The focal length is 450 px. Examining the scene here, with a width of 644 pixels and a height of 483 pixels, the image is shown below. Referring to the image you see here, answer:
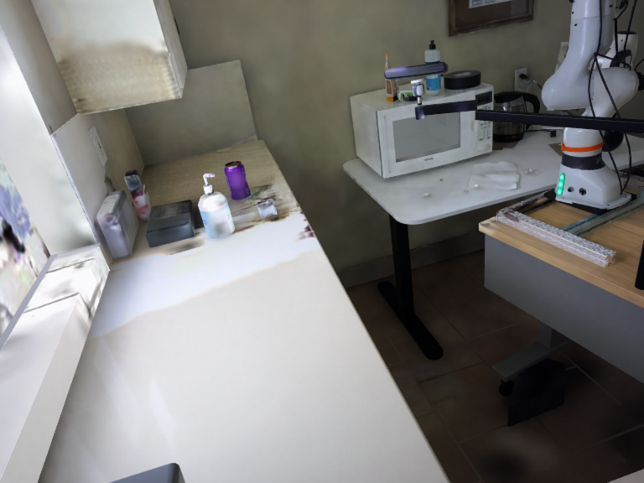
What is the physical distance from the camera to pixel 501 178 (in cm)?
180.4

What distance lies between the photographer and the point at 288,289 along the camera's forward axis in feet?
3.275

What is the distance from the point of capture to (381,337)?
2226 millimetres

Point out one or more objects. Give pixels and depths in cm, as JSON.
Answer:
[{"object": "grey rectangular container", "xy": [121, 220], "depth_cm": 126.4}, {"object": "black tape roll", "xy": [449, 84], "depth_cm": 196.2}, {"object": "dark grey rectangular block", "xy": [182, 223], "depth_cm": 130.4}, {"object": "violet soda can", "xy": [237, 173], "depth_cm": 145.9}, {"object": "soap bottle", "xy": [218, 224], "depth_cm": 125.3}, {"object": "white towel", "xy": [509, 179], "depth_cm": 178.8}]

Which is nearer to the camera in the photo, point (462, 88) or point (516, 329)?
point (462, 88)

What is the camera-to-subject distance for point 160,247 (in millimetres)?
1283

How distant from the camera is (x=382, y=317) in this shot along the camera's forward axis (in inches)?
92.89

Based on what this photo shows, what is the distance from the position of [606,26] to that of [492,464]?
55.90 inches

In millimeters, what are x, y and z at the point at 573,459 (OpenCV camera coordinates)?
(855, 741, 1541)

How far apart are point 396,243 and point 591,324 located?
3.110 ft

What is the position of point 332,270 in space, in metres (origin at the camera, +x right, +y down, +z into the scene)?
(0.024, 0.066, 1.038)

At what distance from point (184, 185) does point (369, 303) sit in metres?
1.218

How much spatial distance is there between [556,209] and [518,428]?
814 millimetres

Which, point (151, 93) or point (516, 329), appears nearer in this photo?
point (151, 93)

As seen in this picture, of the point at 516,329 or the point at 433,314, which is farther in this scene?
the point at 433,314

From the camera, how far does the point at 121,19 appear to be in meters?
1.241

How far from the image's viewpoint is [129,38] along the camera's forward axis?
1.265m

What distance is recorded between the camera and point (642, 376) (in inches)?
46.29
